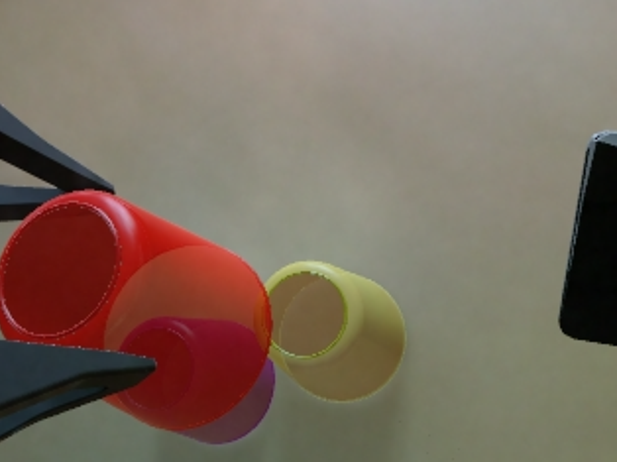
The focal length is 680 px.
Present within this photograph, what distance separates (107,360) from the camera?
0.593 feet

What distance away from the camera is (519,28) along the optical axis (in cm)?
43.9

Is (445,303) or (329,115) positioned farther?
(329,115)

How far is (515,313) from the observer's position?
39.4cm

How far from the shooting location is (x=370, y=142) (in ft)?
1.458

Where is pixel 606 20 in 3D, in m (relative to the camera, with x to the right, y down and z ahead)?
(0.174, -0.124, 0.427)

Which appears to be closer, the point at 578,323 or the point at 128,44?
the point at 578,323

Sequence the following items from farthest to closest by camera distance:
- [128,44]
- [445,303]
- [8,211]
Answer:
[128,44], [445,303], [8,211]

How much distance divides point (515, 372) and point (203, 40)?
0.311 m

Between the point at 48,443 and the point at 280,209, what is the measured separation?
22.2 cm

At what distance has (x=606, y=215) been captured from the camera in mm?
217

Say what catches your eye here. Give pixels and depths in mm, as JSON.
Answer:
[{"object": "yellow plastic cup", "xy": [321, 325], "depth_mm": 333}]

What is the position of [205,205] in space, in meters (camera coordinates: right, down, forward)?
(-0.071, -0.018, 0.463)

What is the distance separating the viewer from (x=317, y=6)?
482 millimetres

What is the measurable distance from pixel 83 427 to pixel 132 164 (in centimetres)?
18.7

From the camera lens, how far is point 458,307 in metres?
0.402

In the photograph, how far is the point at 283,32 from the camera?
0.484 m

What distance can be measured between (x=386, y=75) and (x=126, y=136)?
0.191 metres
